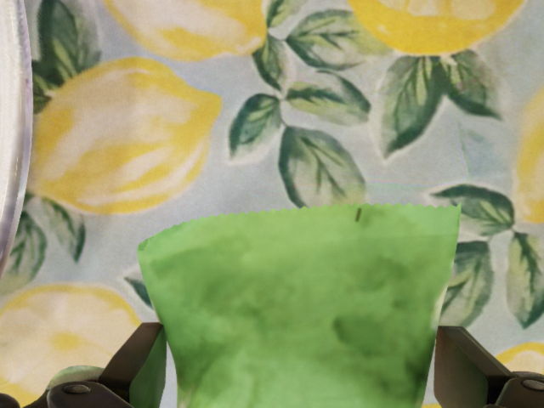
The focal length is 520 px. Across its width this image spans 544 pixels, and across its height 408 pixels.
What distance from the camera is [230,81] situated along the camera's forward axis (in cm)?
22.8

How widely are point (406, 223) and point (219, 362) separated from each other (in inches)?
2.48

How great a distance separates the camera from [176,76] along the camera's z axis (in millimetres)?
230

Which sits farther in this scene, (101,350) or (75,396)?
(101,350)

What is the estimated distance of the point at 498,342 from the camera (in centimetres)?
23.4

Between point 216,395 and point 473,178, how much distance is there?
148mm

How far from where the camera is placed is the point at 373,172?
229 mm

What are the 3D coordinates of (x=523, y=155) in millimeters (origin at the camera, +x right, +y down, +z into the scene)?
(107, -21, 222)

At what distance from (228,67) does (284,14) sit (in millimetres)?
33

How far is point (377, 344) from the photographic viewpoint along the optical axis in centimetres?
14.1

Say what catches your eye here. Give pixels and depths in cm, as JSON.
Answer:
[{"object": "green sachet", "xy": [227, 307], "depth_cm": 13.7}]

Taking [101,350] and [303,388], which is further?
[101,350]

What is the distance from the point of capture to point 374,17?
0.723ft

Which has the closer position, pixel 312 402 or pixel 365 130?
pixel 312 402

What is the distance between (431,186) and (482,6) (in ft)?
0.254

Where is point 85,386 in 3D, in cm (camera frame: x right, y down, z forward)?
(-3.8, 3.7, 10.6)

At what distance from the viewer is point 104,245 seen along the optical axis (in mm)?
243

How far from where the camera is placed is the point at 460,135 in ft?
0.733
